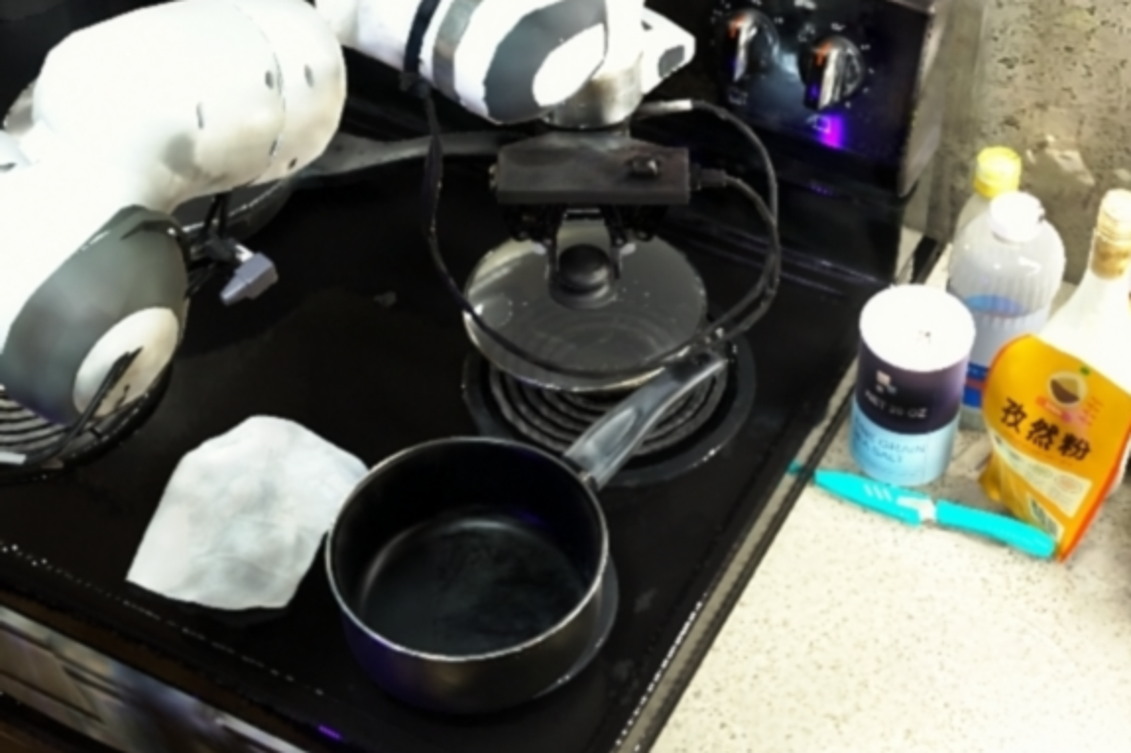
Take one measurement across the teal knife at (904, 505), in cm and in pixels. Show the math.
Actual size ≈ 19.1 cm
Opposite edges: (814, 481), (1054, 547)
Apparent size = √((1054 - 814)² + (547 - 481)²) = 249 px
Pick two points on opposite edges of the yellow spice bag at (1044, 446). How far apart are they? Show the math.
Actual size ≈ 11.1 cm
Opposite edges: (981, 411), (1111, 483)
Apparent size = √((1111 - 981)² + (483 - 411)²) = 149 px
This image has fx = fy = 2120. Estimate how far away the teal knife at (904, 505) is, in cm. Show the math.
Distance from the camera = focal length × actual size / apparent size = 2120 × 19.1 / 249 = 162.6 cm
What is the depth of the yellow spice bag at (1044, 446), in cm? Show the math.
Distance from the camera = focal length × actual size / apparent size = 2120 × 11.1 / 149 = 157.9 cm
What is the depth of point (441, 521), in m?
1.565
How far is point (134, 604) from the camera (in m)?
1.532
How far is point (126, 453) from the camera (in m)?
1.639
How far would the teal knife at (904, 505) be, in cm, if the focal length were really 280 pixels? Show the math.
Distance from the camera = focal length × actual size / apparent size = 280 × 19.1 / 249 = 21.5 cm
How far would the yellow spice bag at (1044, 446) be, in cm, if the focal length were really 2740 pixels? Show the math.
Distance from the camera = focal length × actual size / apparent size = 2740 × 11.1 / 149 = 204.1 cm
